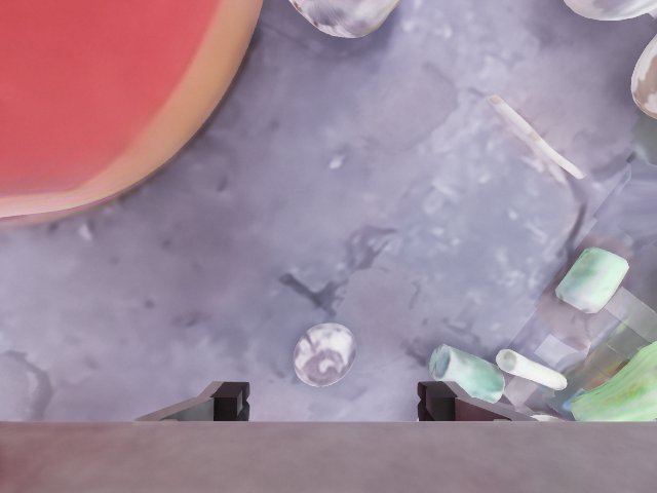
Q: How far off is the surface at (69, 191) from whoever took this picture?
A: 109 millimetres.
Q: please estimate depth for the surface at (126, 9)
A: 64 millimetres.
Q: Give me the range from the camera to the surface at (198, 430).
A: 68 millimetres.
Q: Quick one: the surface at (439, 357) nearer the lens than the surface at (447, 390)? Reply YES or NO.
A: NO.
Q: Let me know the depth of the surface at (647, 79).
A: 108 millimetres.
